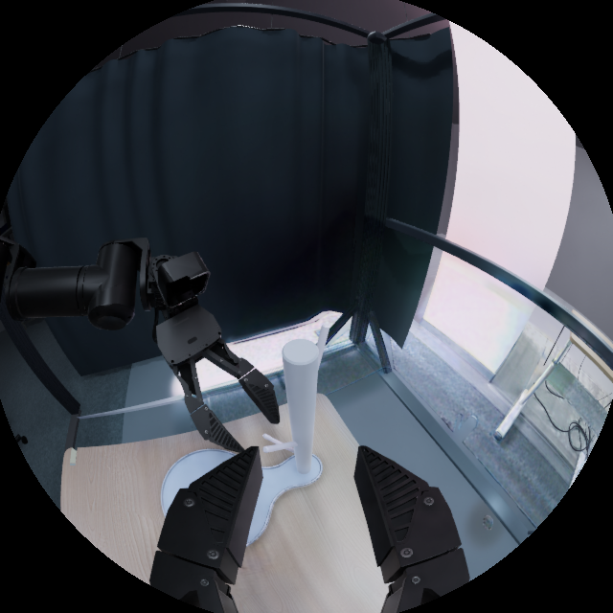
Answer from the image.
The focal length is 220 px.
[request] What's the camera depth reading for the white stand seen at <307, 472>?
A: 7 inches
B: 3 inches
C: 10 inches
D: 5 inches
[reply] C
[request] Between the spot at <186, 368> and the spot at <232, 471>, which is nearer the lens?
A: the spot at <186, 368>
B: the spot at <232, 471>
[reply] B
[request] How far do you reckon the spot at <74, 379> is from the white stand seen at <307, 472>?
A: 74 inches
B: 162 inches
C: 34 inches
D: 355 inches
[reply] A
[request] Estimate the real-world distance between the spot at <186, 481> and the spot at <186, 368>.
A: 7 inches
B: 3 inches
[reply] A
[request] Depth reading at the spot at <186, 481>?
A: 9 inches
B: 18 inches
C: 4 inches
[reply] A
